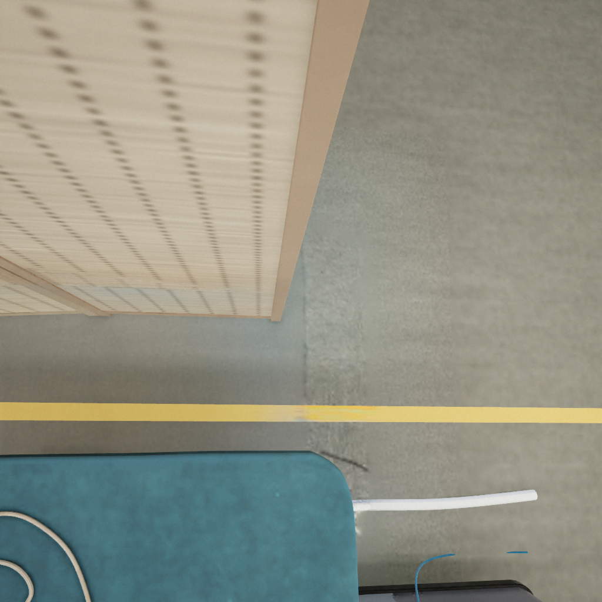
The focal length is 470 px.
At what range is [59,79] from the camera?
276 mm

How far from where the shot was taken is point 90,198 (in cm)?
45.6

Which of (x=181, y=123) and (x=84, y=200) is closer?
(x=181, y=123)

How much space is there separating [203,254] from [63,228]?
0.178 meters

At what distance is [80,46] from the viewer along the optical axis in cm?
24.8

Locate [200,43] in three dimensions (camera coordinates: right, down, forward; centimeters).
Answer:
(-5.2, -13.4, 24.4)

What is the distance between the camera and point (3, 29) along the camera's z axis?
236 mm

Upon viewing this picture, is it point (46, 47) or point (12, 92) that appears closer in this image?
point (46, 47)

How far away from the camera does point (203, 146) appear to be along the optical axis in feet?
1.152

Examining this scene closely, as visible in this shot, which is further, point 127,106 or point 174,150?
point 174,150

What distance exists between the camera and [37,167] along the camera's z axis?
0.390 meters

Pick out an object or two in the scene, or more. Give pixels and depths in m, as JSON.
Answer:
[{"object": "beige rope", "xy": [43, 527], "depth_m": 0.521}]

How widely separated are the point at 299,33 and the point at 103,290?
802 millimetres

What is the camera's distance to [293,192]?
1.402ft

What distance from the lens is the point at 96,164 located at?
383 mm

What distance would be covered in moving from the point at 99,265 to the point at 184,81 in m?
0.514

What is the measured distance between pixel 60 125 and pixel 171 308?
843mm

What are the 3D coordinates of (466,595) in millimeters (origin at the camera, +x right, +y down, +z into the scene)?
(382, 680, 1087)
